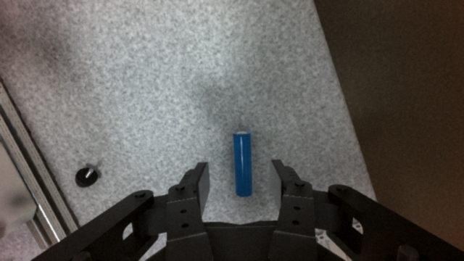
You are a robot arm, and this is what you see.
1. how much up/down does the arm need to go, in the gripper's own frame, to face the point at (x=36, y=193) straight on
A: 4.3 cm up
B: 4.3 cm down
B
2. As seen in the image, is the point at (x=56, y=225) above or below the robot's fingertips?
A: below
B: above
A
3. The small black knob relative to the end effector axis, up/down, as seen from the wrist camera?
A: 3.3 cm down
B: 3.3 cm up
A
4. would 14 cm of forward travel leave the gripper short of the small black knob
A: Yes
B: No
B
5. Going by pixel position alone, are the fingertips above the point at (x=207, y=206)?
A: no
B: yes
B
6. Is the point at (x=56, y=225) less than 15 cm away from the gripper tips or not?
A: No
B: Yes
A
